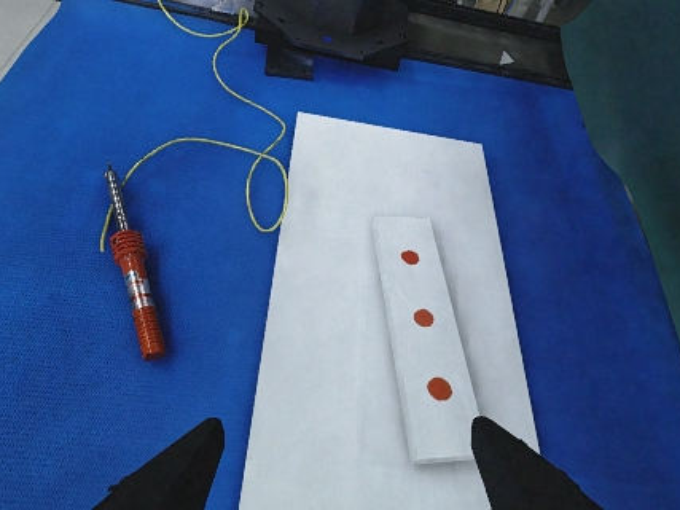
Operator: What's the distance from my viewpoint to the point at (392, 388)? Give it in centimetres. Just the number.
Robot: 37.0
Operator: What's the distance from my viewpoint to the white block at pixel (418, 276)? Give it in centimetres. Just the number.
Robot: 41.6
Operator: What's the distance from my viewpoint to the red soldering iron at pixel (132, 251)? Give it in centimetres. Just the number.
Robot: 39.1
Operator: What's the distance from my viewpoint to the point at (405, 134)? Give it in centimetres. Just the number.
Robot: 54.8
